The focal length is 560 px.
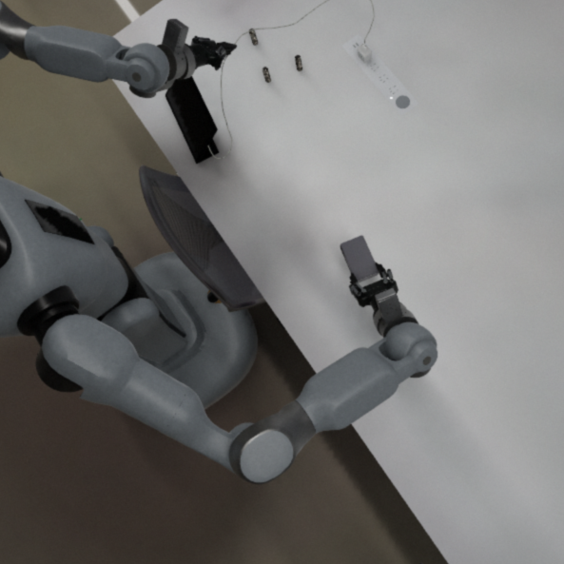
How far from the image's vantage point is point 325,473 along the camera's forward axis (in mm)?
2045

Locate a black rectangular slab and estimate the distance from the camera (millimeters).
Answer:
(197,128), 1472 millimeters

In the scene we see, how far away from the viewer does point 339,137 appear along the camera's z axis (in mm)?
1485

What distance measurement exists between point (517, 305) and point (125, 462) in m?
1.558

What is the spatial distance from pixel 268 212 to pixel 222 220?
12.7 cm

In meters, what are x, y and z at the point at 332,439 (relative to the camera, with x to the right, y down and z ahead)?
(0.186, 0.582, 2.062)

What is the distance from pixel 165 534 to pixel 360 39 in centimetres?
182.2

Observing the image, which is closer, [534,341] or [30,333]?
[30,333]

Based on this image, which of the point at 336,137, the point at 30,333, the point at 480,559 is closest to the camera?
the point at 30,333

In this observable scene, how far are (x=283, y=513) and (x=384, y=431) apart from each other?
2.908 feet

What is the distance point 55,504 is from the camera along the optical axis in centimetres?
215.8

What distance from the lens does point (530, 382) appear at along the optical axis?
131.4 centimetres

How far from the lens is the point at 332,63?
152.5 centimetres

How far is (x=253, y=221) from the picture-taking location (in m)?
1.476

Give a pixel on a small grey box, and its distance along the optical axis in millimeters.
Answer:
[366, 269], 1303 millimeters

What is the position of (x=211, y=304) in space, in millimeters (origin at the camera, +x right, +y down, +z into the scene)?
(-244, 79, 1931)

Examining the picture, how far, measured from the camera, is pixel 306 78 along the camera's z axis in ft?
5.010

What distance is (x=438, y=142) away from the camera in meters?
1.446

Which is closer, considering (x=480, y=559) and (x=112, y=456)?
(x=480, y=559)
